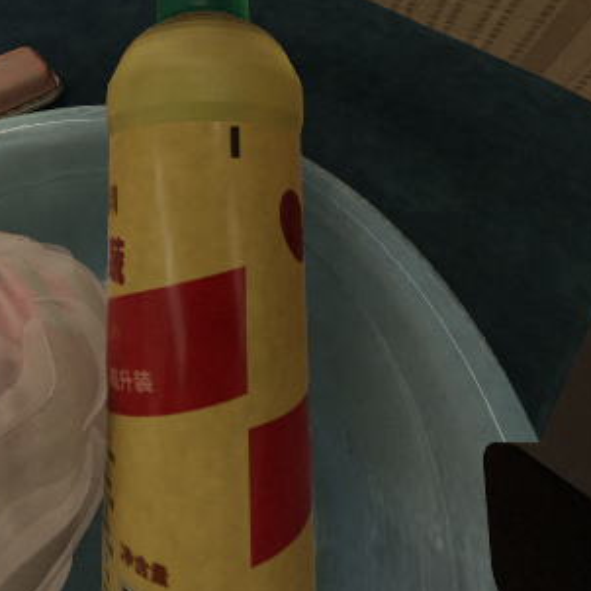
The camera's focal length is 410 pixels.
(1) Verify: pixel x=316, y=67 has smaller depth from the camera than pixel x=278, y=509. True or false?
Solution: False
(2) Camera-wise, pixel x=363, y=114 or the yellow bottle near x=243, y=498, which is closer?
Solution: The yellow bottle near x=243, y=498
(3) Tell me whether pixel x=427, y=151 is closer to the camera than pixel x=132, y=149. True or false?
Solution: False
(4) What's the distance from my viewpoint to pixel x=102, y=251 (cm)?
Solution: 20.7 cm
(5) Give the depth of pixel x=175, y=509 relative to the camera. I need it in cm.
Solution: 11.2 cm
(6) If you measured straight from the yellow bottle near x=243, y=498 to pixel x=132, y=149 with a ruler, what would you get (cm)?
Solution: 8.8 cm
